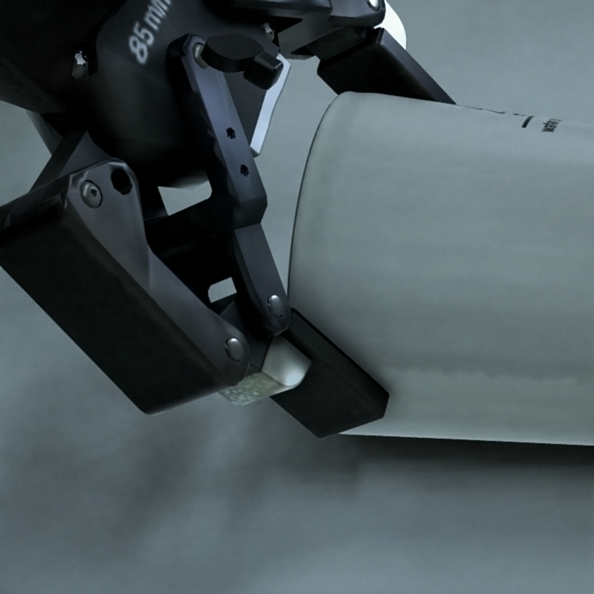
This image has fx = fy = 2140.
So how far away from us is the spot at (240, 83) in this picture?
It's about 490 mm away.
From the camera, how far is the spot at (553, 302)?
Around 480 mm.
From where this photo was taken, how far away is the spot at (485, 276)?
Roughly 482 mm.
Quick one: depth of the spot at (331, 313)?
The depth is 490 mm.
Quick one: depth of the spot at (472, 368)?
489 mm.
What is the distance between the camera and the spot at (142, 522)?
524 mm from the camera.
